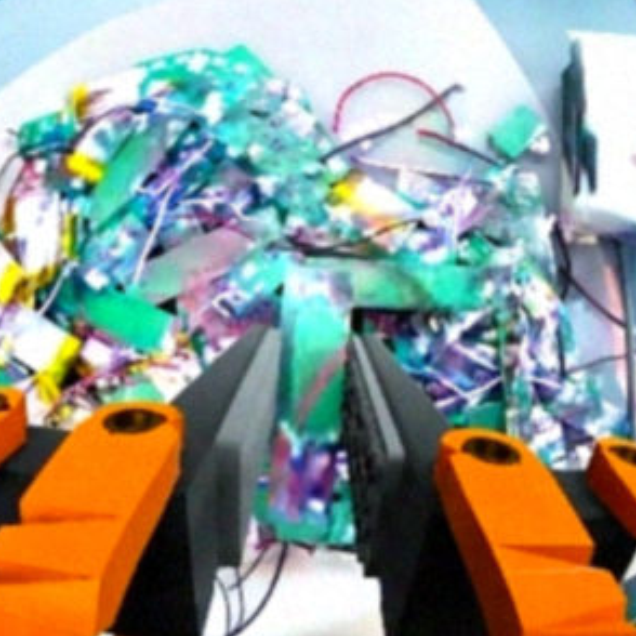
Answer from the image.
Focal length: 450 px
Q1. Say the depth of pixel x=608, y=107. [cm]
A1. 16.4

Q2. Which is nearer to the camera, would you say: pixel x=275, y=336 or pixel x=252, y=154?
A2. pixel x=275, y=336

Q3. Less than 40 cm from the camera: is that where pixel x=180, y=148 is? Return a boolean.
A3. true

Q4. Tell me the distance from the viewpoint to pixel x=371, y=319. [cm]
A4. 16.4

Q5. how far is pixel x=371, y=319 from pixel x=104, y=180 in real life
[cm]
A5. 12.5

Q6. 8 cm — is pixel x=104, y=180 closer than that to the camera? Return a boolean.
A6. false

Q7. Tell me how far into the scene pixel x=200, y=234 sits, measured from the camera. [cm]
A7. 17.3

